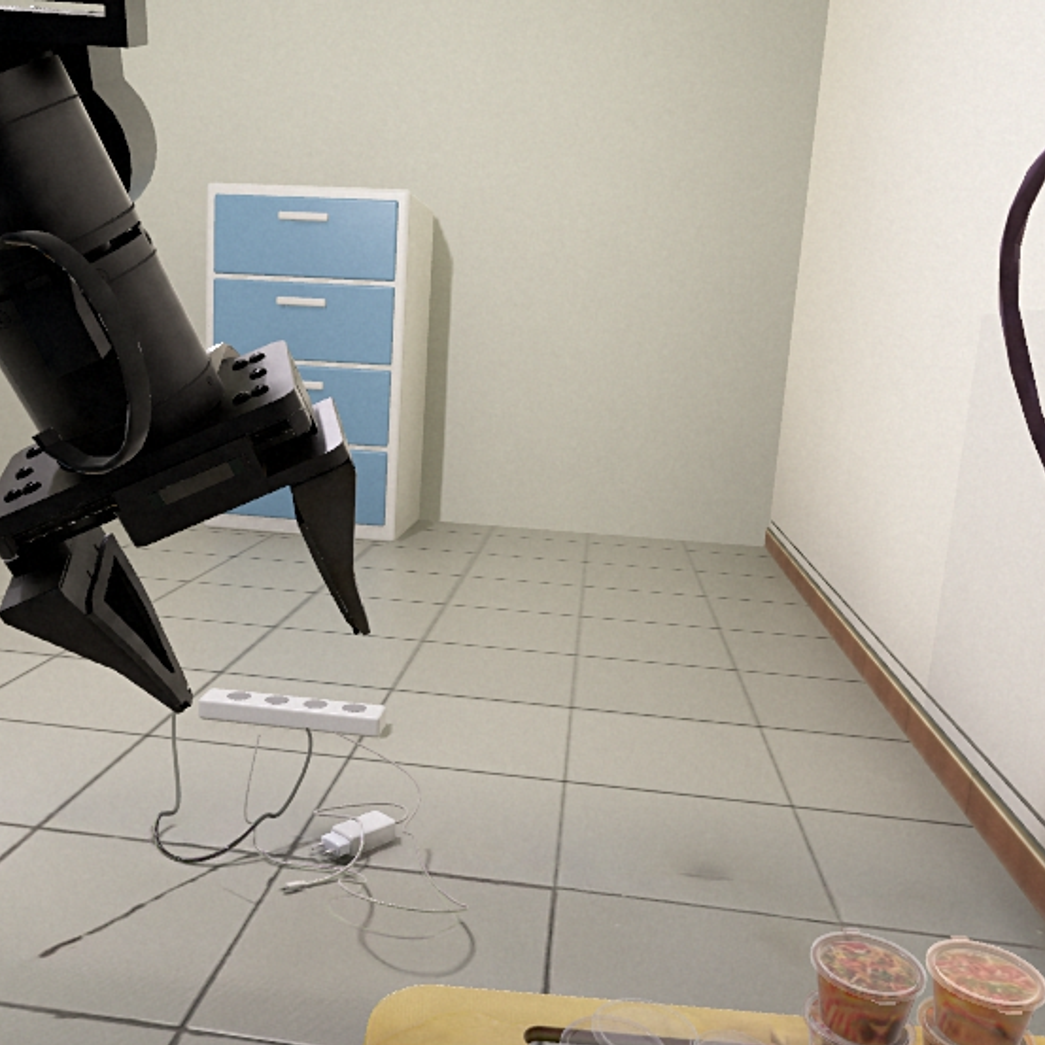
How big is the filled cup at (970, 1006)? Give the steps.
True size ≈ 5.6 cm
Edge pixels: (953, 1042), (1000, 948)
Apparent size = √((1000 - 953)² + (1042 - 948)²) = 105 px
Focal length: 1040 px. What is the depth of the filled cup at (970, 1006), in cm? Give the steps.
Depth = focal length · true size / apparent size = 1040 · 5.6 / 105 = 55.5 cm
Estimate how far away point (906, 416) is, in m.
1.854
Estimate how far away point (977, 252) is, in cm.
154.8
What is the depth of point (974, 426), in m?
1.503
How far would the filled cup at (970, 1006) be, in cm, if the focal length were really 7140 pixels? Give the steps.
Depth = focal length · true size / apparent size = 7140 · 5.6 / 105 = 380.8 cm
